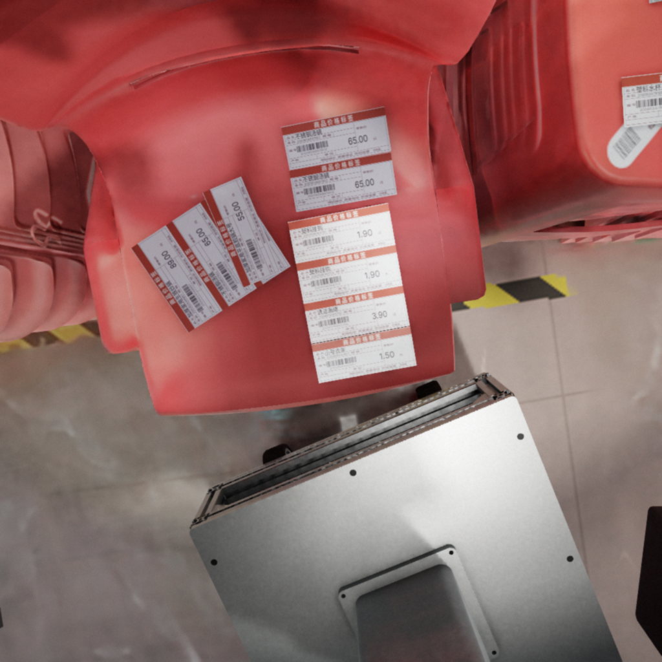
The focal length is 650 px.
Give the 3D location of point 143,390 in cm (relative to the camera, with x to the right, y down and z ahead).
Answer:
(-39.0, 12.3, 135.6)

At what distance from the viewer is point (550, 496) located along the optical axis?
0.94 m

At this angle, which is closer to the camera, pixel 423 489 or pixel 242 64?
pixel 242 64

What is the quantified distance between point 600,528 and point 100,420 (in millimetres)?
1084

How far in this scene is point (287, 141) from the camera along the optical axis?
1.920 feet

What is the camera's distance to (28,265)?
1.887ft

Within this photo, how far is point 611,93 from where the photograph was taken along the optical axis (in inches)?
20.11

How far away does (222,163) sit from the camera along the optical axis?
0.59m

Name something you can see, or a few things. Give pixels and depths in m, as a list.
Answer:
- white label (187, 295): 0.605 m

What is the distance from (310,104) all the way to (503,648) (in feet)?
2.72

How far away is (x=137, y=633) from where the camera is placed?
1.43 m

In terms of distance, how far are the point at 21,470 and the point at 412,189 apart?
3.783 feet

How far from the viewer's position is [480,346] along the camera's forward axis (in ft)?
4.41

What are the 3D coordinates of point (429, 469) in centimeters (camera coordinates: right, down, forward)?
(14.2, 19.9, 94.0)

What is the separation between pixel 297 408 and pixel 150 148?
2.781ft

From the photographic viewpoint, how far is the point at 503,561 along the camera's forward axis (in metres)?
0.96

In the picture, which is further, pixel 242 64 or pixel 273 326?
pixel 273 326

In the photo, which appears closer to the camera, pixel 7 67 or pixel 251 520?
pixel 7 67
